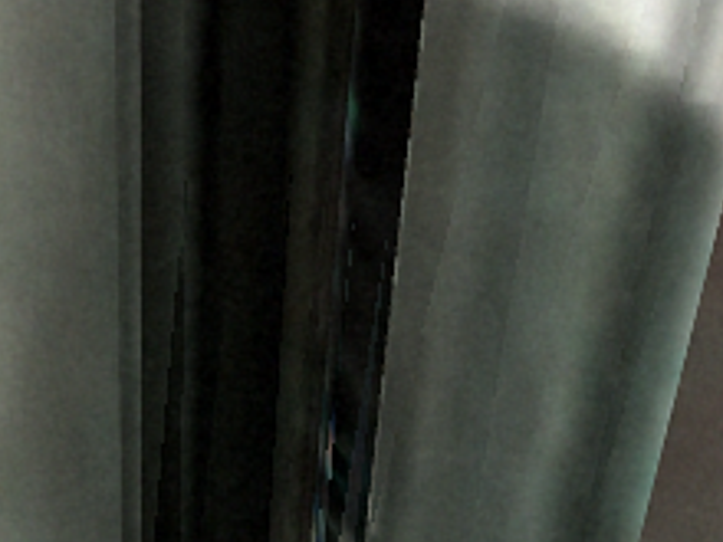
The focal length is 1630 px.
Input: What's the camera's distance to pixel [474, 458]?
A) 33 mm
B) 159 mm
C) 345 mm
D) 73 mm
Output: D
Input: What distance separates pixel [409, 103] from the camera?
A) 68 mm
B) 108 mm
C) 43 mm
Output: A
Input: Depth of pixel [540, 422] from the viewer?
A) 19 mm
B) 30 mm
C) 46 mm
D) 71 mm
Output: D
Input: Need depth of pixel [514, 50] from the camera.
A) 128 mm
B) 60 mm
C) 28 mm
D) 270 mm
Output: B
Input: Give me the depth of pixel [553, 517].
A) 75 mm
B) 49 mm
C) 32 mm
Output: A
Input: Say the depth of pixel [412, 280].
A) 69 mm
B) 148 mm
Output: A
Input: Could you estimate how far pixel [642, 484] is from the camera?
A) 36 mm
B) 16 mm
C) 7 mm
D) 78 mm
Output: D
